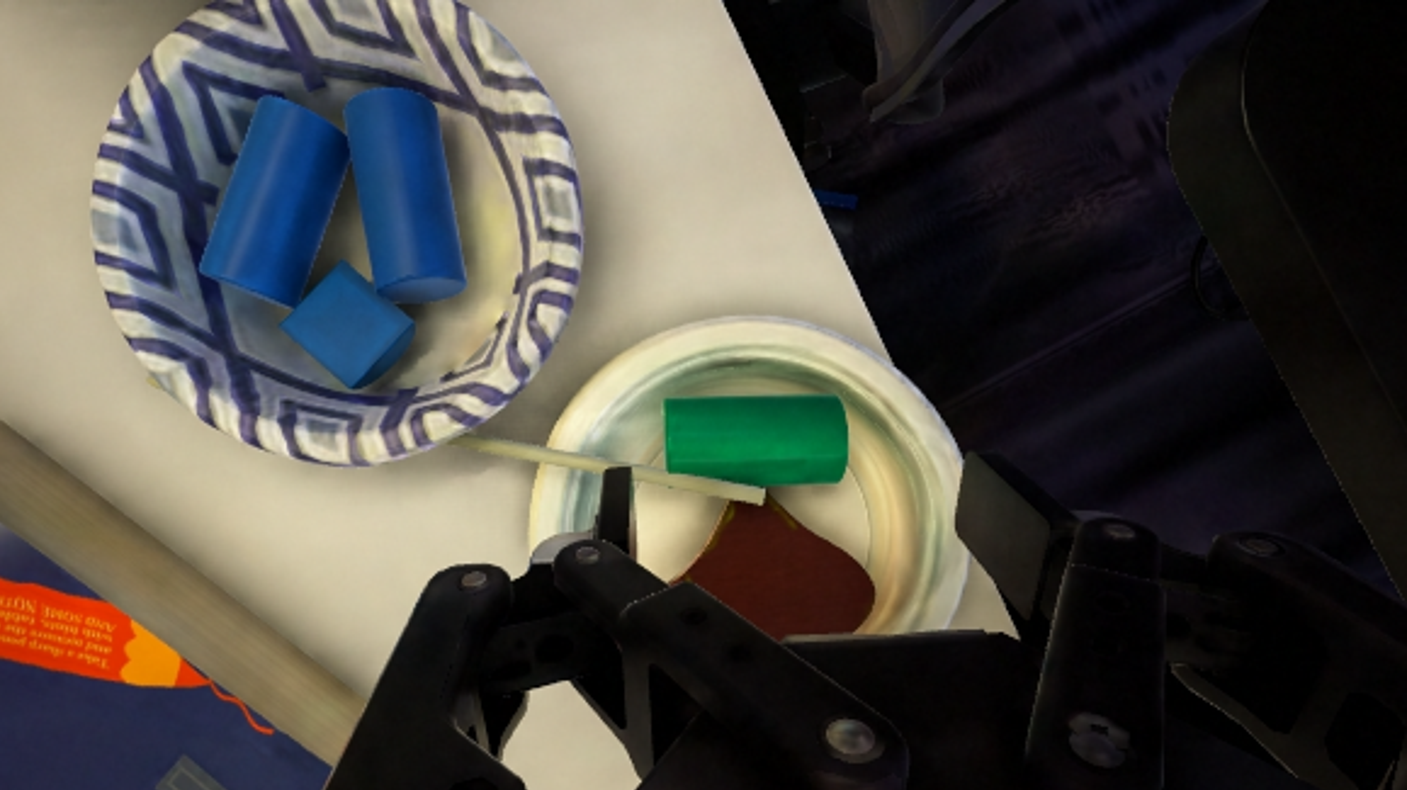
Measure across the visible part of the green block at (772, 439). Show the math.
Real size ≈ 6.0 cm
Opposite edges: (663, 439), (847, 439)
Size in pixels = 847 - 663 = 184 px
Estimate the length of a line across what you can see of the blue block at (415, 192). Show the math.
Real size ≈ 2.8 cm
Opposite edges: (360, 202), (449, 187)
Size in pixels = √((449 - 360)² + (202 - 187)²) = 90 px
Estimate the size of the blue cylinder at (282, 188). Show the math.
Real size ≈ 6.0 cm
Opposite edges: (245, 293), (311, 112)
Size in pixels = √((311 - 245)² + (293 - 112)²) = 193 px
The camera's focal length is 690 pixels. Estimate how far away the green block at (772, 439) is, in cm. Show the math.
Distance = focal length × real size / size in pixels = 690 × 6.0 / 184 = 22.5 cm
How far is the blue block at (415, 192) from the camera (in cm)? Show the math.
Distance = focal length × real size / size in pixels = 690 × 2.8 / 90 = 21.5 cm
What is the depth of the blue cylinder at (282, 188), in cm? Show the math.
Distance = focal length × real size / size in pixels = 690 × 6.0 / 193 = 21.5 cm
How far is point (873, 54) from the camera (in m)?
0.584
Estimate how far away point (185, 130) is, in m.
0.220
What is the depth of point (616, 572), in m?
0.112
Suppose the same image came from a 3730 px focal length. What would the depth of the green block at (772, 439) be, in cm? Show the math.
Distance = focal length × real size / size in pixels = 3730 × 6.0 / 184 = 121.6 cm
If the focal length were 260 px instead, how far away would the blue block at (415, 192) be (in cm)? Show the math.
Distance = focal length × real size / size in pixels = 260 × 2.8 / 90 = 8.1 cm
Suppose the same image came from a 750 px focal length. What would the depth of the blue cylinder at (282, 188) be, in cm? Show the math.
Distance = focal length × real size / size in pixels = 750 × 6.0 / 193 = 23.3 cm
